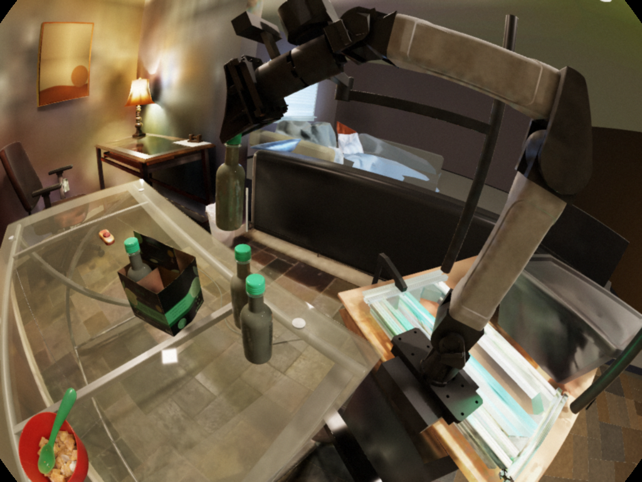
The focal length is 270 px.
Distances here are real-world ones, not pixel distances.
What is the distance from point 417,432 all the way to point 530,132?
464 millimetres

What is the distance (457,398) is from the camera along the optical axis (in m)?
0.338

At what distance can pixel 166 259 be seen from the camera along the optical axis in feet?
1.255

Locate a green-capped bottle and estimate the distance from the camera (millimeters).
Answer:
(136, 263), 368 millimeters

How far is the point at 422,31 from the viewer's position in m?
0.199

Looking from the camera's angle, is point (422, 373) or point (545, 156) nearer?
point (545, 156)

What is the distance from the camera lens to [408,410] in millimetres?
360

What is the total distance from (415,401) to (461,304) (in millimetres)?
189

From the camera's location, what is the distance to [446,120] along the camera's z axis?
0.586 m

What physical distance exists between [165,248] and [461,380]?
533 mm

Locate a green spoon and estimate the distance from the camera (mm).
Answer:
(66, 405), 190 mm

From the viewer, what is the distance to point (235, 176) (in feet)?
1.283

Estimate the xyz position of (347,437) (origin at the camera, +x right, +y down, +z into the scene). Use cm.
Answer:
(9.4, 70.6, 77.7)

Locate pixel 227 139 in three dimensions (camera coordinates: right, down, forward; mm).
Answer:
(-138, -150, 361)

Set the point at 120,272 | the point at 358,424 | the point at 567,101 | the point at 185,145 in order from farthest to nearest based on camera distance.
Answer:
the point at 185,145 > the point at 358,424 > the point at 120,272 > the point at 567,101

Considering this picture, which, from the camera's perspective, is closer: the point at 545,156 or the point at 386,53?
the point at 545,156

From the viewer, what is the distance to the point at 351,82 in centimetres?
64.9

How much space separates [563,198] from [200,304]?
0.592 meters

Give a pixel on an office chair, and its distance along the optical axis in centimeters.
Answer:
(24, 189), 98.8 centimeters

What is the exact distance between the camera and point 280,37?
12.44 inches
